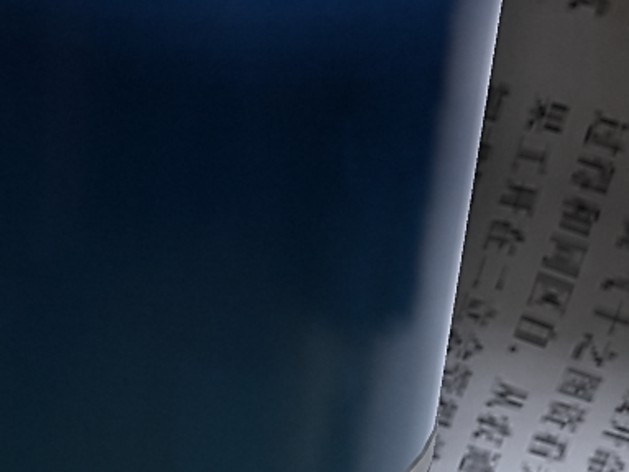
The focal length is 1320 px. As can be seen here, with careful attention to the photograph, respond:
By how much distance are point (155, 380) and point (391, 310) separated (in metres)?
0.013

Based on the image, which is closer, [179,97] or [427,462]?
[179,97]

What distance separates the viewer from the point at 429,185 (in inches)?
2.54

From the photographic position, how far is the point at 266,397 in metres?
0.063

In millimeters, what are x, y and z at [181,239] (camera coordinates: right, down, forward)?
(-6, 0, 58)

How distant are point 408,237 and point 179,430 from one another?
1.4 cm

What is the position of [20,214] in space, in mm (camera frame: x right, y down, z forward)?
(-13, -1, 58)

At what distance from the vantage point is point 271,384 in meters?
0.063

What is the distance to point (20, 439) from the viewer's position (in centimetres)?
6.3

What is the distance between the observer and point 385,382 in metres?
0.068

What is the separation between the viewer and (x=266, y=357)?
2.45 inches

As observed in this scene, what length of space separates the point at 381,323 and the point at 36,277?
17mm

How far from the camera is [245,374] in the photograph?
0.204 ft

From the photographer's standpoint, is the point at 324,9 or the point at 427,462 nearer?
the point at 324,9

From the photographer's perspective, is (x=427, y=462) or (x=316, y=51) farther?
(x=427, y=462)

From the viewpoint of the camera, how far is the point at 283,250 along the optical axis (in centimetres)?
6.0

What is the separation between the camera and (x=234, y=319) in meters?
0.061

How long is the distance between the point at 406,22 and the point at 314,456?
0.022 meters

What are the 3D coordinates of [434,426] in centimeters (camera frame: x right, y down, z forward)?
(0.7, 1.1, 7.8)
